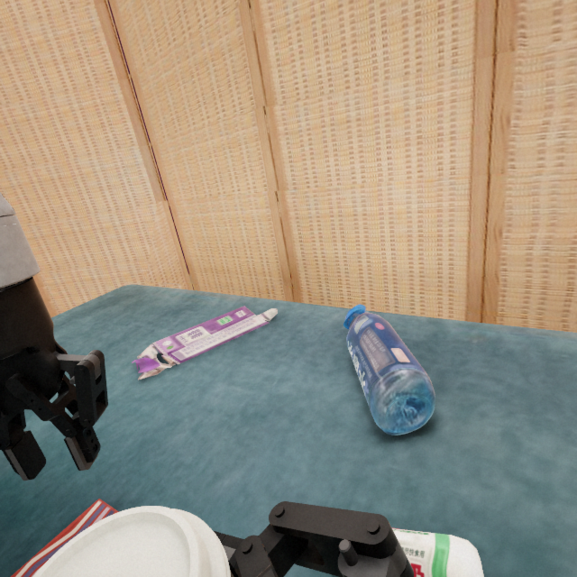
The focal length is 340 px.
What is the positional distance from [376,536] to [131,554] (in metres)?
0.099

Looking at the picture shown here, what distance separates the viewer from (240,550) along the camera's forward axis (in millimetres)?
147

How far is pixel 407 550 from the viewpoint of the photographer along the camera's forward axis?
0.806 ft

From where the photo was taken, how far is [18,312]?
24.6 cm

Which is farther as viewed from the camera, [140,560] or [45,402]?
[45,402]

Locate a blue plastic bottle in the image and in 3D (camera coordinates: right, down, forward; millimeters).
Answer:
(378,364), at (109, 93, 412)

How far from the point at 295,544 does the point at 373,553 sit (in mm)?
44

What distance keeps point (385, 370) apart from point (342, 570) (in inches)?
11.30

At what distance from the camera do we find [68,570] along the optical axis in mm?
136

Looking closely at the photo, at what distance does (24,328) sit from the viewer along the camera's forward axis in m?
0.250

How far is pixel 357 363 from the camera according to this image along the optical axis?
45.2 cm

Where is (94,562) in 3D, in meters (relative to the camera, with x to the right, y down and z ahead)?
(-0.079, 0.111, 0.138)

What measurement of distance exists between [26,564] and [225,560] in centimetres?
29.0

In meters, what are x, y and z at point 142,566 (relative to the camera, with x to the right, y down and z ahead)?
(-0.057, 0.109, 0.133)

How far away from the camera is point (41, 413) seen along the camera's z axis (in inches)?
10.56

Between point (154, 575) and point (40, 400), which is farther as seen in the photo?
point (40, 400)

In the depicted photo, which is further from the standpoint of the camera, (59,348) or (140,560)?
(59,348)

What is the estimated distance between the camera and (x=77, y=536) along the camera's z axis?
0.474 feet
